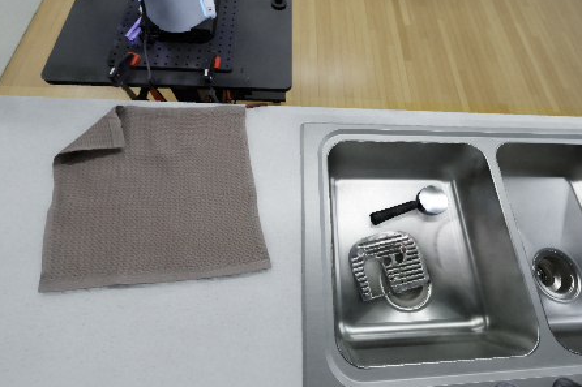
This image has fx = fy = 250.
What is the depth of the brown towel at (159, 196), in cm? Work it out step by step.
Actual size ≈ 34.5 cm
Edges: (52, 200), (256, 193)
Size in the image = √((256 - 52)² + (200 - 193)²) = 204 px
Depth = focal length × actual size / size in the image = 250 × 34.5 / 204 = 42.3 cm
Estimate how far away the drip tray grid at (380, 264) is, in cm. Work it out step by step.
Actual size ≈ 17.2 cm
Edges: (352, 272), (422, 253)
Size in the image = √((422 - 352)² + (272 - 253)²) = 73 px
Depth = focal length × actual size / size in the image = 250 × 17.2 / 73 = 58.9 cm
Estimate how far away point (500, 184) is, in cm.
53.9
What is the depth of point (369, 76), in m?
1.741
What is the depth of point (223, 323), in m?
0.395
